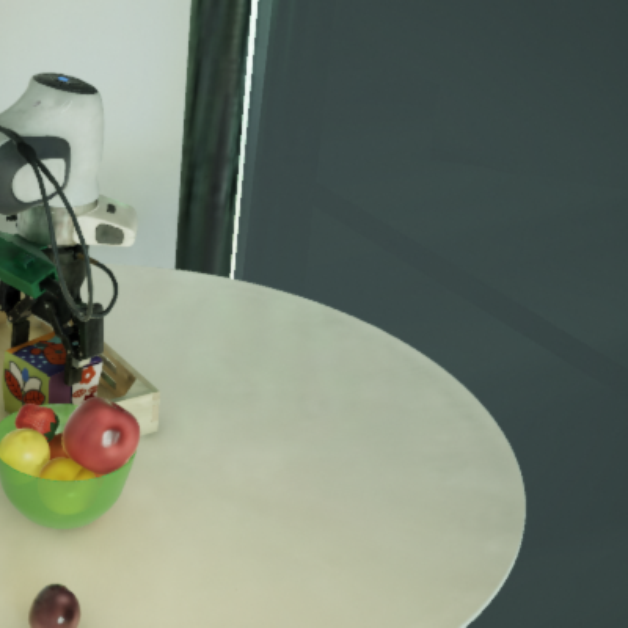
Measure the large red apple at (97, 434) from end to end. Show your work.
Real size ≈ 7.8 cm
Endpoints: (67, 419), (134, 453)
Size in the image = √((134 − 67)² + (453 − 419)²) = 75 px
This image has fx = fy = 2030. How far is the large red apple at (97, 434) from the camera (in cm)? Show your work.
Depth = focal length × real size ÷ size in the image = 2030 × 7.8 ÷ 75 = 211.1 cm
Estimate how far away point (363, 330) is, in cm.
255.3
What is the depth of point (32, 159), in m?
1.974
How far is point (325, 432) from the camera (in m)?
2.331
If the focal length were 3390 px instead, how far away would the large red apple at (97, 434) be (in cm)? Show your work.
Depth = focal length × real size ÷ size in the image = 3390 × 7.8 ÷ 75 = 352.6 cm
